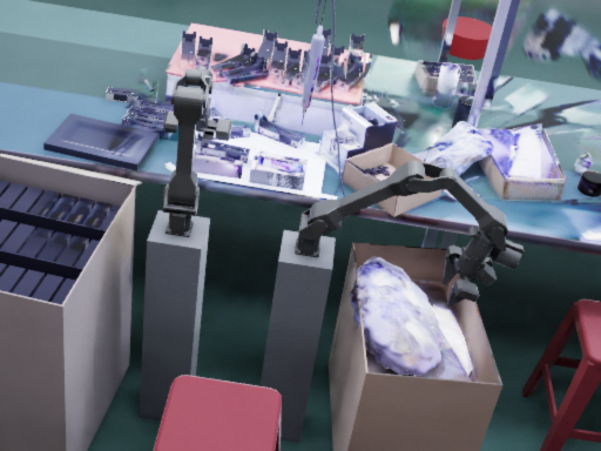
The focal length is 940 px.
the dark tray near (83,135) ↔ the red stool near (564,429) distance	5.4 ft
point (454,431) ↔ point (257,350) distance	2.7 ft
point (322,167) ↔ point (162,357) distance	2.4 ft
